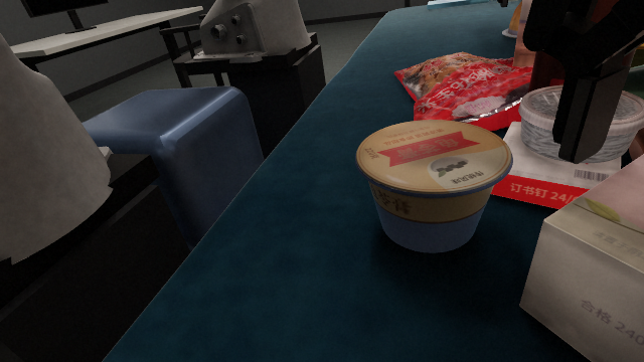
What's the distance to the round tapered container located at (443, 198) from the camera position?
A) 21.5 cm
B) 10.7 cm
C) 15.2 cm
C)

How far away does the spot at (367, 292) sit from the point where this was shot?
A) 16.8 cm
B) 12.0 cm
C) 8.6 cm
A)

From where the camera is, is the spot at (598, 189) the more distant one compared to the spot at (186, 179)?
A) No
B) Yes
A)

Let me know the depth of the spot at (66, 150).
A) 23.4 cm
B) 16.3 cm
A)

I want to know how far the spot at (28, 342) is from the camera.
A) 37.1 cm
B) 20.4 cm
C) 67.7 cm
B)

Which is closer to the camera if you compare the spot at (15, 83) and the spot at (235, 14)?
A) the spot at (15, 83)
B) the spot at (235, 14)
A)

